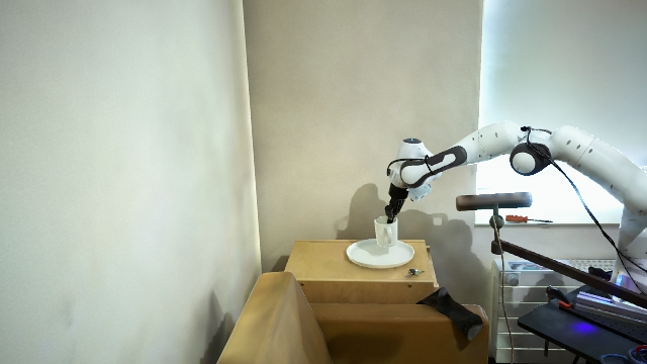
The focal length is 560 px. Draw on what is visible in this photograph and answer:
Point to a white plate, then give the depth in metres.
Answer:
(393,256), 2.181 metres

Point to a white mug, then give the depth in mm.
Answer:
[389, 231], 2078 mm

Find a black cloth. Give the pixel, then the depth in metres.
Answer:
[457,314], 1.793 metres

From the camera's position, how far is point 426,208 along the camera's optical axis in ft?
7.906

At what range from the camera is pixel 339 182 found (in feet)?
7.923

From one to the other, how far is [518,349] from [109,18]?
6.839 ft

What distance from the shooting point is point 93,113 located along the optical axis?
1.073 metres

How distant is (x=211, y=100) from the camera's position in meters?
1.827

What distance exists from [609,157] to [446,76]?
80.9 centimetres

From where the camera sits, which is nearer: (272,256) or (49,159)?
(49,159)

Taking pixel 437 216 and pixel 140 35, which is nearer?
pixel 140 35

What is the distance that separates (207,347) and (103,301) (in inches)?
28.32

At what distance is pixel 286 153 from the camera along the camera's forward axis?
240.2 centimetres

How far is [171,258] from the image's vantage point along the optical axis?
1464 mm

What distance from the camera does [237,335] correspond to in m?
1.445

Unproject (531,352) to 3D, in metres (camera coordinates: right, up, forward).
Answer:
(0.894, -0.733, 2.407)

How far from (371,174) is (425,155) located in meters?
0.425

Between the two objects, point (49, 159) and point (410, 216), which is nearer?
point (49, 159)

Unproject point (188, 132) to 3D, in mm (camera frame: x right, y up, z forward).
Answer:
(-387, 140, 1603)

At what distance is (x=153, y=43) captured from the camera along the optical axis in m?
1.358
